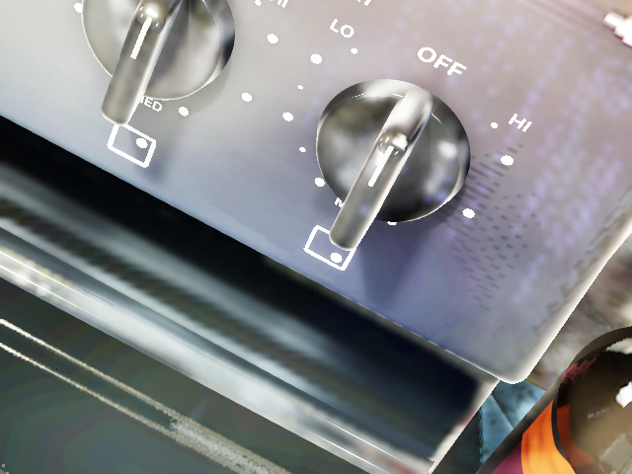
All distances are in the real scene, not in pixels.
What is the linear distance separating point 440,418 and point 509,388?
0.436ft

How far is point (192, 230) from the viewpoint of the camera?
2.279 ft

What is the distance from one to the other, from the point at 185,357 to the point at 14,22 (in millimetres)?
202

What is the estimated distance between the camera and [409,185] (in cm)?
56.7

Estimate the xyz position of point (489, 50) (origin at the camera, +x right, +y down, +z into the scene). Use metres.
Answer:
(0.047, -0.050, 0.536)

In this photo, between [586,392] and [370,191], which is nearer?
[370,191]

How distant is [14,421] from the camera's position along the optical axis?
73.9 centimetres

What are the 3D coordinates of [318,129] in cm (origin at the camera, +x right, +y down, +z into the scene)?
(0.1, -3.1, 57.1)

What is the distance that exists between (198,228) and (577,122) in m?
0.190

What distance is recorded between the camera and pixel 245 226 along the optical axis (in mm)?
610

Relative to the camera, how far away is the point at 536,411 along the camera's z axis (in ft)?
2.309

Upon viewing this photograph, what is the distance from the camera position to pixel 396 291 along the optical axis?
0.605 m

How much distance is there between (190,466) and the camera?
2.446 ft

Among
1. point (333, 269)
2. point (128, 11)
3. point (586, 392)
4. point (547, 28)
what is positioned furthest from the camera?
point (586, 392)

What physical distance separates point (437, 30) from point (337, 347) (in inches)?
7.97

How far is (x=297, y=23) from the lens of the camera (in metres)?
0.553

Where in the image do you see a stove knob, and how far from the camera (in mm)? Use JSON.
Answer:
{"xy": [377, 150], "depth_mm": 541}

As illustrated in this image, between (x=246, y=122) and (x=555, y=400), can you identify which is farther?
(x=555, y=400)
